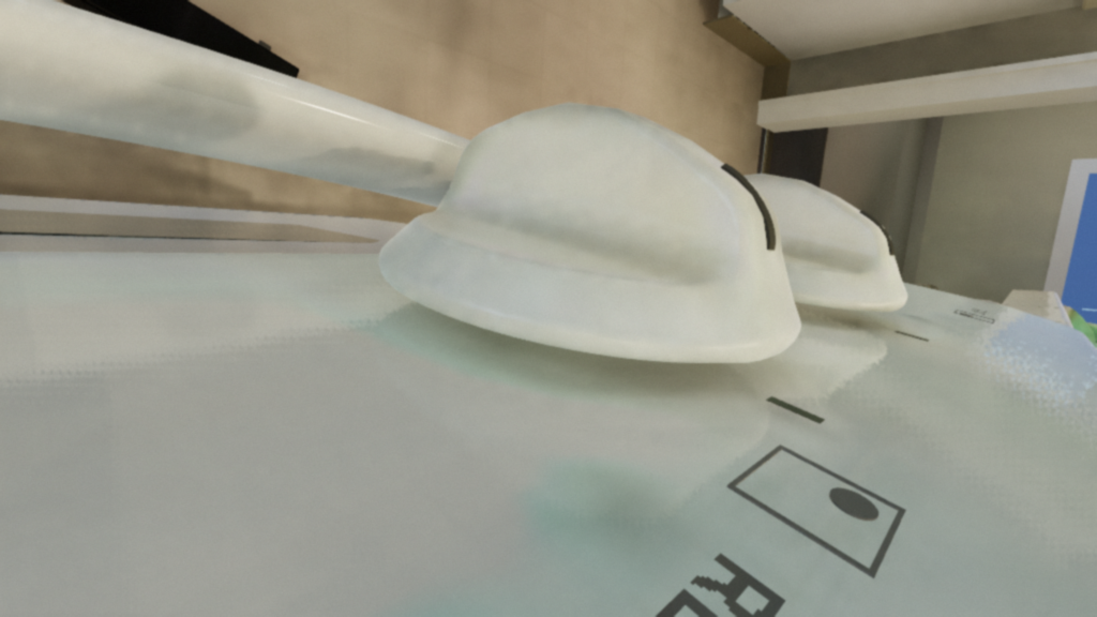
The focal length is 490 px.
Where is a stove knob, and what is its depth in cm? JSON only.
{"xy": [651, 285], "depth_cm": 5.1}
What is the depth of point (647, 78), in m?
1.433
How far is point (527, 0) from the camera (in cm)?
108.7
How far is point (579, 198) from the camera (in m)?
0.067
